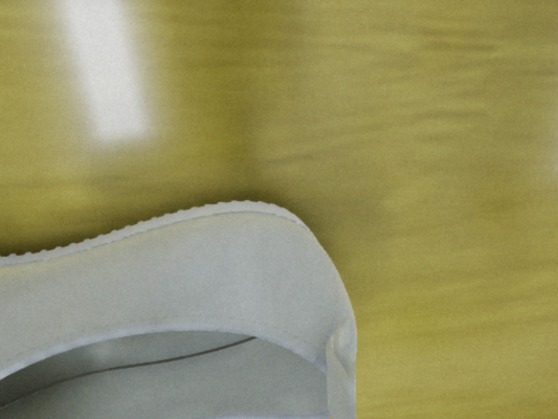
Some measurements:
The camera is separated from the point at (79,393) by 18.4 centimeters.
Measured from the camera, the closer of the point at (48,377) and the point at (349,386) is the point at (349,386).
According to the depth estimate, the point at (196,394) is 16.2 centimeters from the camera.
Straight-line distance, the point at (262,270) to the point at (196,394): 5.3 centimeters.
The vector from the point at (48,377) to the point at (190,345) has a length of 5.6 centimeters.
